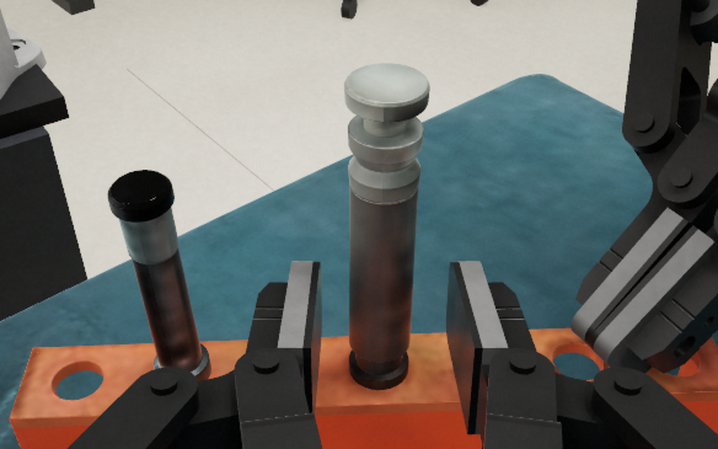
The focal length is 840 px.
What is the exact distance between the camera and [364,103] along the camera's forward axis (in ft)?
0.523

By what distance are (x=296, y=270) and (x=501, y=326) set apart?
4.8cm

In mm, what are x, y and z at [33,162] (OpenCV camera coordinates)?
(-181, -34, 467)

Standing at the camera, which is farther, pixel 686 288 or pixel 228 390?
pixel 686 288

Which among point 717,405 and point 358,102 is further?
point 717,405

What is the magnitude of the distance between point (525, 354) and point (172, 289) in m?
0.080

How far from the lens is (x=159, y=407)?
147mm

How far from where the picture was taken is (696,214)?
0.200m

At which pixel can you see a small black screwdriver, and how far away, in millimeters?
(140, 194), 173 millimeters

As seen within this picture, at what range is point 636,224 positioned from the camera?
0.684 feet

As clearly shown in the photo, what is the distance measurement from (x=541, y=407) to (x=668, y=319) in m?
0.063

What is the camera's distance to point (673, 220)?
0.199 meters

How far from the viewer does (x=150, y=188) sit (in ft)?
0.571

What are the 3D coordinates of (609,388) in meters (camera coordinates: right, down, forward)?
(0.045, 0.030, 0.153)

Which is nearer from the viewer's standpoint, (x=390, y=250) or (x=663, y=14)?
(x=390, y=250)

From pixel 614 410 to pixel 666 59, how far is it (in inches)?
4.12

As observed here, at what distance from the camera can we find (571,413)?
15.4 centimetres

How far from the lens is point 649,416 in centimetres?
14.6
